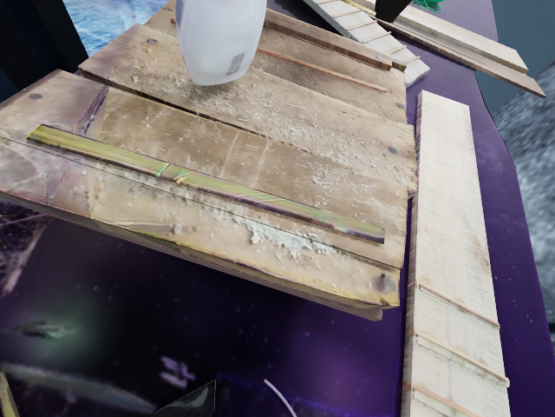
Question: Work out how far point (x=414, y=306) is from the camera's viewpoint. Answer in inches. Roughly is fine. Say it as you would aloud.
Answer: seven inches

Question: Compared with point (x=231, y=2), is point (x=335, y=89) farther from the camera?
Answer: yes

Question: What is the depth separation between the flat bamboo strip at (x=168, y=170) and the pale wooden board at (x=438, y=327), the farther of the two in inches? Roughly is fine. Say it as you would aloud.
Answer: two inches

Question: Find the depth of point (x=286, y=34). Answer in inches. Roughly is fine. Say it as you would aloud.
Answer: nine inches

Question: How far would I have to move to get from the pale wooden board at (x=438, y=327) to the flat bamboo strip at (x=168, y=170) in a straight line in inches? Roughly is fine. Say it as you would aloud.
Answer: eight inches

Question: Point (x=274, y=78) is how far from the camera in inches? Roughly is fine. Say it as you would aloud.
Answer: seven inches

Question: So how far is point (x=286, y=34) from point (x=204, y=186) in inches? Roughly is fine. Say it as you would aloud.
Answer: eight inches

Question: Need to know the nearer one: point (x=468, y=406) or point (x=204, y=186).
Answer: point (x=204, y=186)

